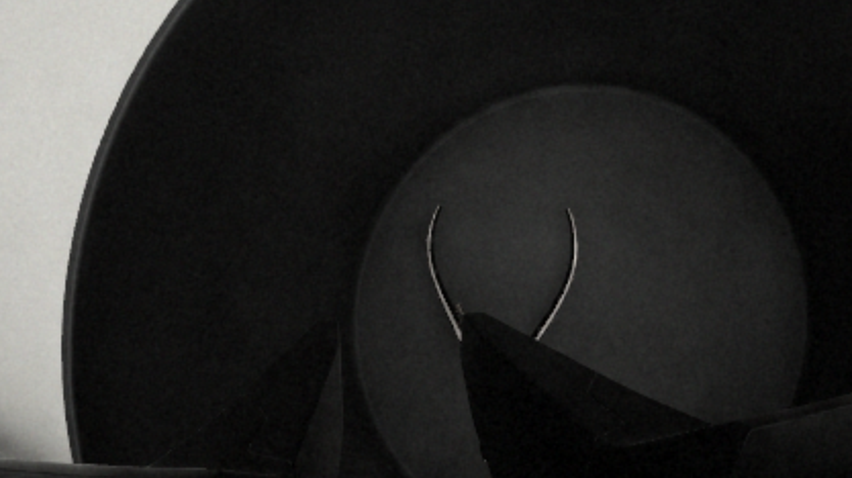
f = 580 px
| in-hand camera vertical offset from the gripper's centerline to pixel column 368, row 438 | Down 90 millimeters. |
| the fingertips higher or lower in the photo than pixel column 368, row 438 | Higher. |
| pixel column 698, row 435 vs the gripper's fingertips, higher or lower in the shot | Lower. |
